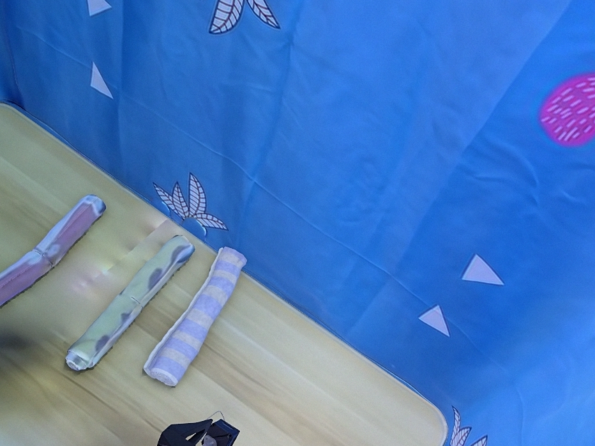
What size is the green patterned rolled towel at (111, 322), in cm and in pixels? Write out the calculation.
Physical span ~ 26.3 cm
Edges: (71, 368), (187, 239)
Apparent span = sqrt((187 - 71)**2 + (368 - 239)**2) = 173 px
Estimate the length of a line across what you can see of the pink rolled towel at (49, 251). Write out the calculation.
Physical span ~ 4.2 cm
Edges: (40, 241), (59, 261)
Apparent span = sqrt((59 - 40)**2 + (261 - 241)**2) = 28 px
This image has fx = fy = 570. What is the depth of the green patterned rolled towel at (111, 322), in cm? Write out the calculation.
Distance = focal length * physical span / apparent span = 570 * 26.3 / 173 = 86.7 cm
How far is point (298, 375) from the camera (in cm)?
93.9
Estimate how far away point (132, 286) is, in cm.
90.3
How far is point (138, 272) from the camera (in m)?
0.921
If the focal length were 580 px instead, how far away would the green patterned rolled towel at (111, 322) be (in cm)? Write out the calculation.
Distance = focal length * physical span / apparent span = 580 * 26.3 / 173 = 88.2 cm
